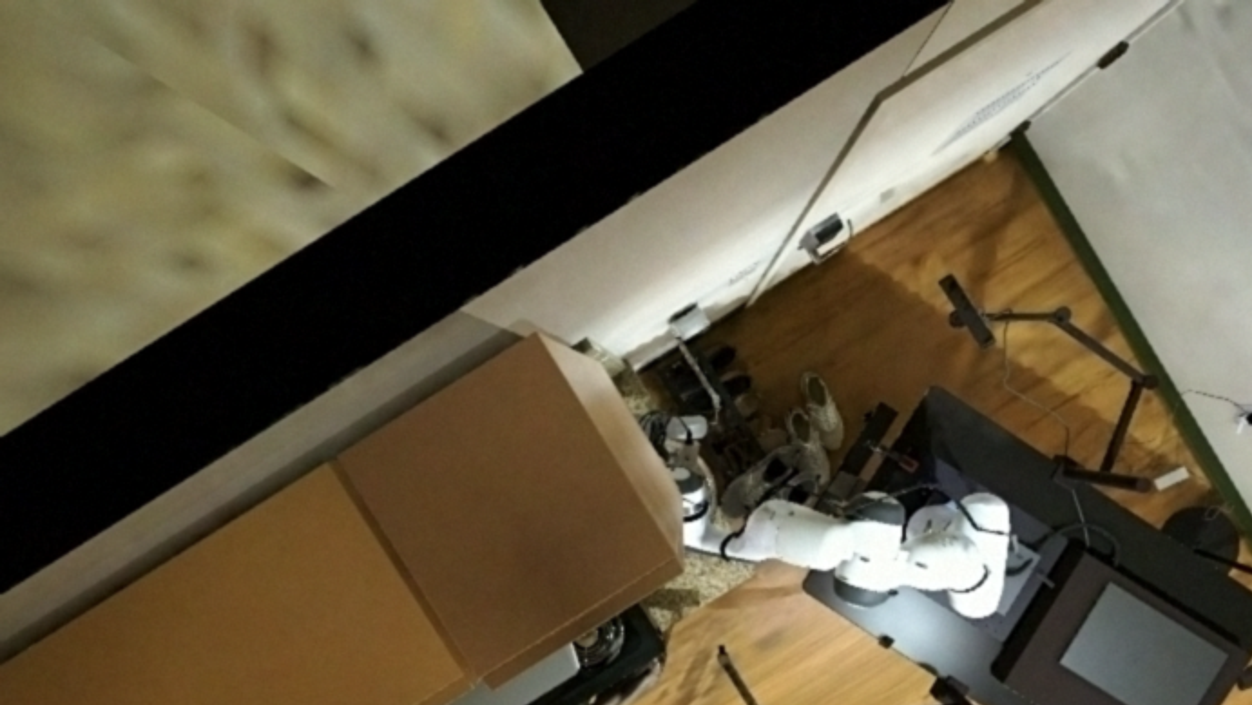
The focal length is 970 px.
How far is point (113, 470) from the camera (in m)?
0.80
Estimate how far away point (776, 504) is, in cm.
181.0
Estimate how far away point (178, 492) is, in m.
0.83
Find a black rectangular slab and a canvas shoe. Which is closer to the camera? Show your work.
Black rectangular slab: pixel (1156, 649), depth ≈ 230.2 cm
Canvas shoe: pixel (816, 388), depth ≈ 322.8 cm
Comparison: 230.2 < 322.8
Closer to the camera: black rectangular slab
